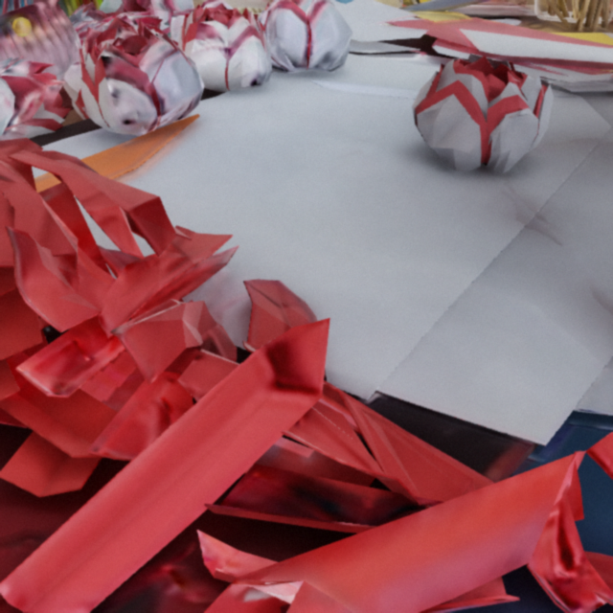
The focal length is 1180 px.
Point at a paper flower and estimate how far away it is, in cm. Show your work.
Location: (117, 76)
Edge pixels: (83, 102), (193, 62)
Span in the image = √((193 - 83)² + (102 - 62)²) = 117 px
True span ≈ 5.3 cm
Distance = focal length × true span / span in the image = 1180 × 5.3 / 117 = 53.5 cm
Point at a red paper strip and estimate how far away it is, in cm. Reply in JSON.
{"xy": [188, 484], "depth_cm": 26.3}
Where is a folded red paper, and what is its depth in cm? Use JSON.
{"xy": [185, 323], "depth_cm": 29.3}
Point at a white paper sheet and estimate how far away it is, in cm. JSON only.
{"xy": [518, 45], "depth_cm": 71.4}
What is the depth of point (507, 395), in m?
0.338
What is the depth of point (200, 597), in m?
0.251
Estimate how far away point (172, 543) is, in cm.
26.8
